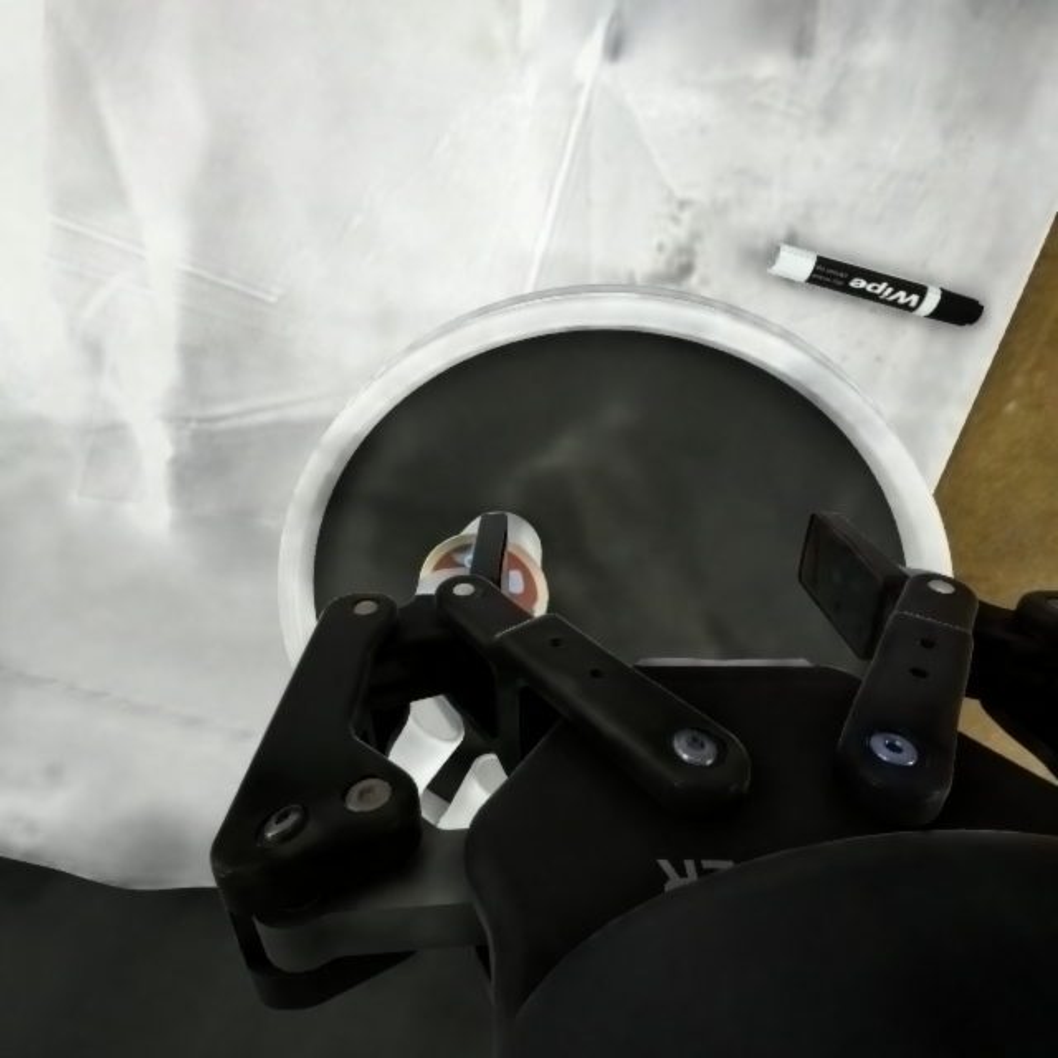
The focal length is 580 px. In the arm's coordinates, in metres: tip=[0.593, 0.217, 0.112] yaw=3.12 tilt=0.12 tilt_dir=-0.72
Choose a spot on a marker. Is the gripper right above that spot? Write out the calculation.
Marker: pixel (900, 291)
Going straight down, the gripper lands at: (634, 461)
Gap right in the image ≈ 0.161 m
Gap up in the image ≈ 0.066 m
Image right, in the arm's axes = (cos(yaw), sin(yaw)) = (cos(3.12), sin(3.12)) = (-1.000, 0.022)
Image up, in the arm's axes = (-sin(yaw), cos(yaw)) = (-0.022, -1.000)
Move = gap right × image right + gap up × image up = 0.161 × (-1.000, 0.022) + 0.066 × (-0.022, -1.000) = (-0.162, -0.062) m
Target = tip + move = (0.593, 0.217) + (-0.162, -0.062) = (0.431, 0.155) m
Length of the move = √((-0.162)² + (-0.062)²) = 0.173 m
Lined up (within 0.02 m)? 0.173 ≥ 0.02, so no
